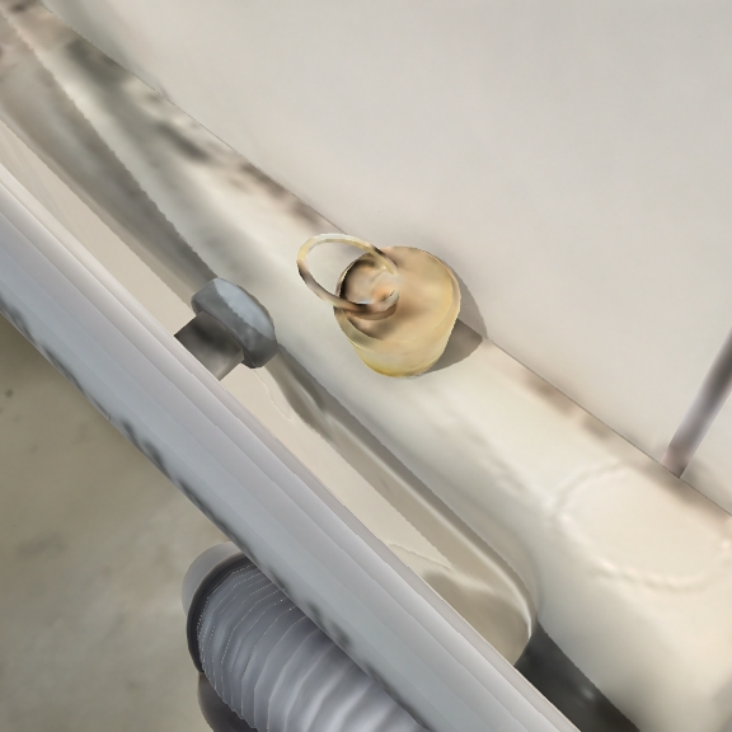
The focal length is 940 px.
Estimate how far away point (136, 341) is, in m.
0.138
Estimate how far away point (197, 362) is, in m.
0.143
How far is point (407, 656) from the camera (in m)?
0.134
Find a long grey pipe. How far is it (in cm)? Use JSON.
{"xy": [268, 498], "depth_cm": 13.6}
